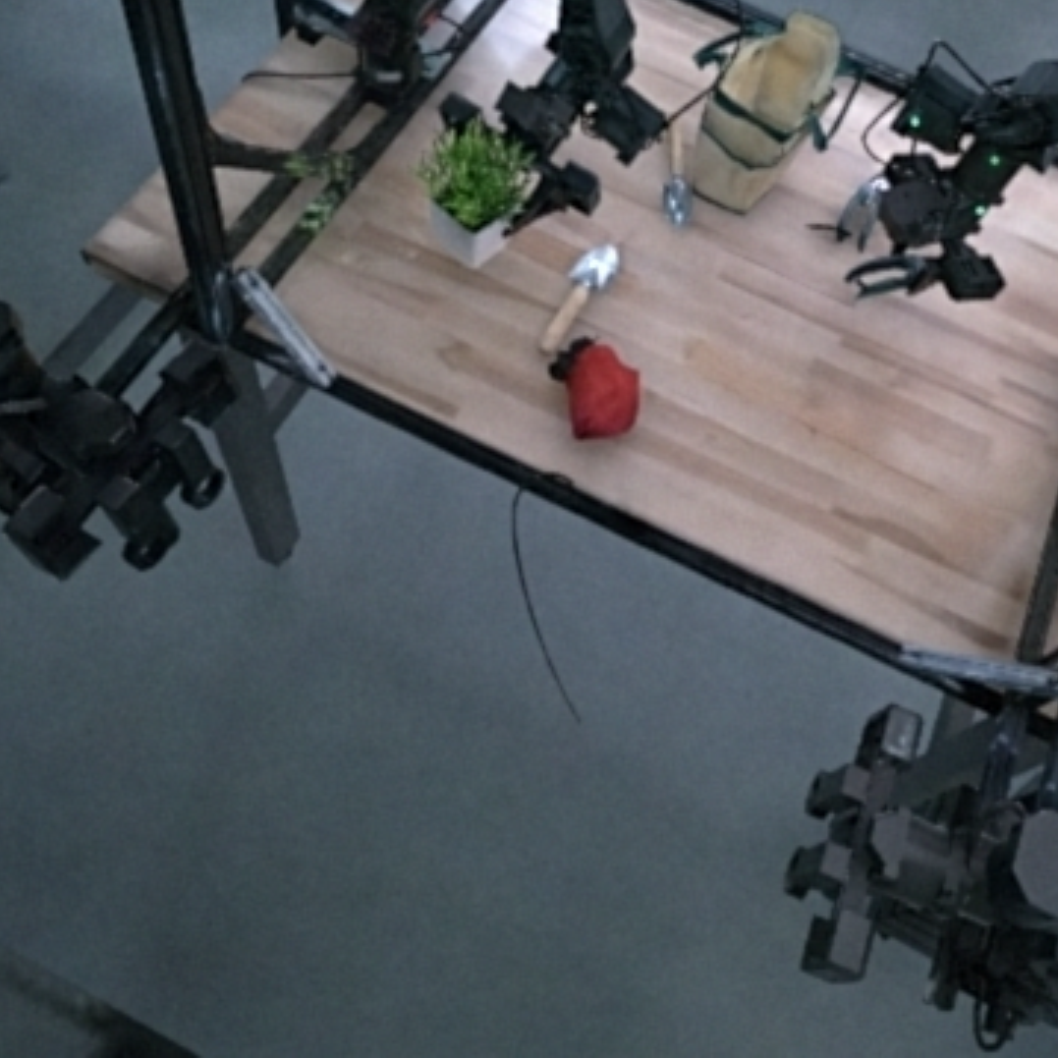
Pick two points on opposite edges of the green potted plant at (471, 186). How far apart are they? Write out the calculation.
Physical span ≈ 9.9 cm
Opposite edges: (428, 156), (512, 216)
Apparent span = √((512 - 428)² + (216 - 156)²) = 103 px
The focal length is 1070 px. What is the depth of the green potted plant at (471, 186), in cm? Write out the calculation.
Distance = focal length · physical span / apparent span = 1070 · 9.9 / 103 = 102.8 cm
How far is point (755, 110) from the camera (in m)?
1.355
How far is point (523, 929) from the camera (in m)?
1.676
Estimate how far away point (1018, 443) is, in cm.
117.2
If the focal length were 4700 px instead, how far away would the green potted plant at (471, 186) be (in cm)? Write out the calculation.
Distance = focal length · physical span / apparent span = 4700 · 9.9 / 103 = 451.7 cm
